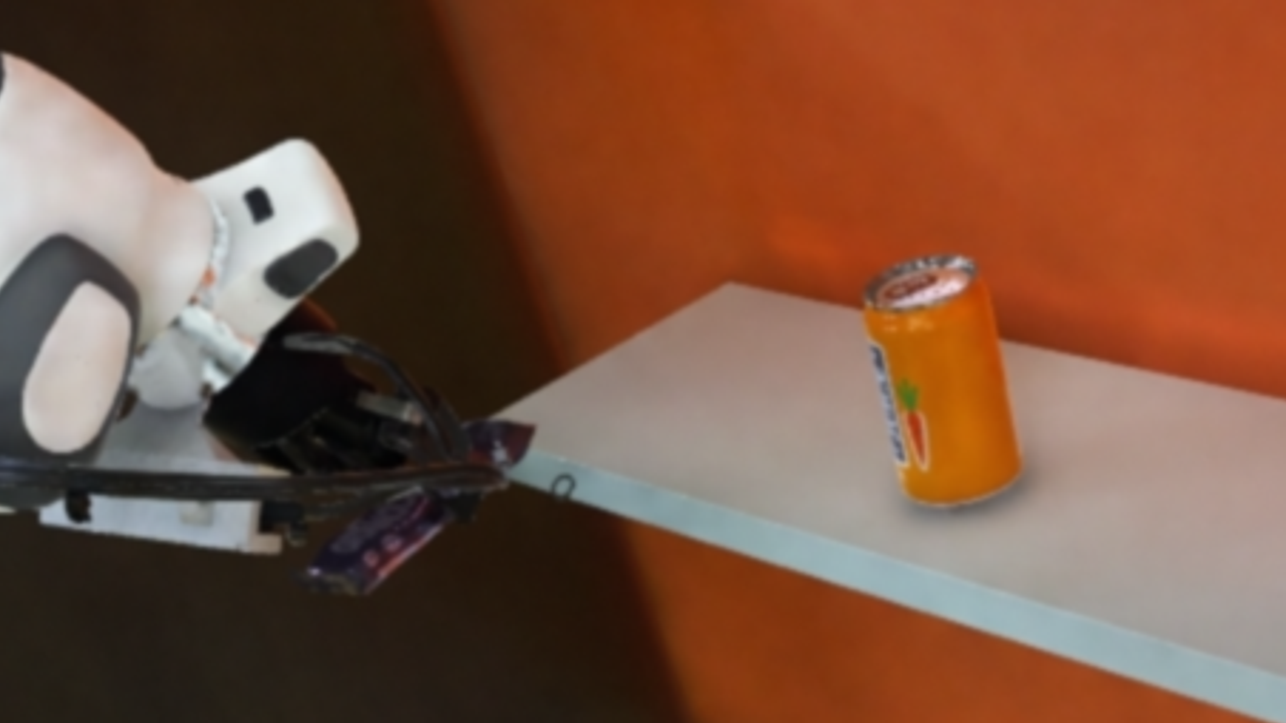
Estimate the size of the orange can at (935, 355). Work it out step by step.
Physical size ≈ 11.5 cm
Opposite edges: (916, 259), (967, 506)
Size in the image = sqrt((967 - 916)^2 + (506 - 259)^2) = 252 px
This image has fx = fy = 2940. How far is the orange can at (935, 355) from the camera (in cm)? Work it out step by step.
Depth = focal length * physical size / size in the image = 2940 * 11.5 / 252 = 134.2 cm
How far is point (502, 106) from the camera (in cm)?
176.2
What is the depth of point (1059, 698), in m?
1.637
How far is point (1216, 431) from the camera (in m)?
1.343
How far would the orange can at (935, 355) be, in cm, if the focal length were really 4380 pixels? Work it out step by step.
Depth = focal length * physical size / size in the image = 4380 * 11.5 / 252 = 199.9 cm
